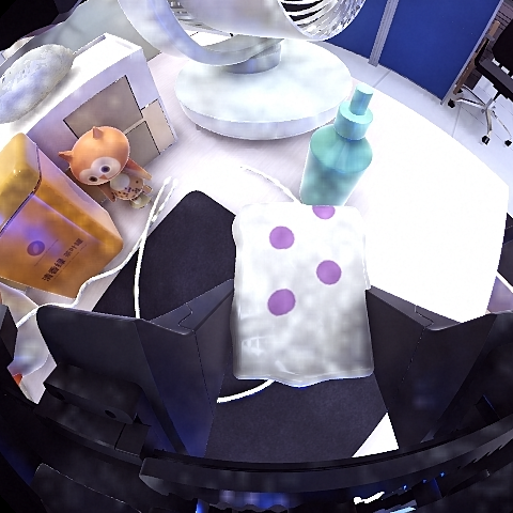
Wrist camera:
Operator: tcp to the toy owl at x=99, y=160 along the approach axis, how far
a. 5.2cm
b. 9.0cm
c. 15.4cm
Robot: a
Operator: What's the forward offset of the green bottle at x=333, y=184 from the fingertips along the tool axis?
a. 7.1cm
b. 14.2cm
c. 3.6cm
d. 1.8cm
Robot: a
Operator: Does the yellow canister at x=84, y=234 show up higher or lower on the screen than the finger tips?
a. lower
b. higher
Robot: b
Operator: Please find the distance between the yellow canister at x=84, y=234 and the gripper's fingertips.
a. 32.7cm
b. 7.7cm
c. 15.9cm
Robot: c
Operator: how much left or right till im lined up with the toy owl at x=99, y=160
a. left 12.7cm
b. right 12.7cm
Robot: a
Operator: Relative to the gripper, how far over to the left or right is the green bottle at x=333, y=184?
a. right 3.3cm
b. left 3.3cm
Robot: a
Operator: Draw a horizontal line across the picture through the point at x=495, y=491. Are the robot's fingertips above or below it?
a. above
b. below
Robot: a
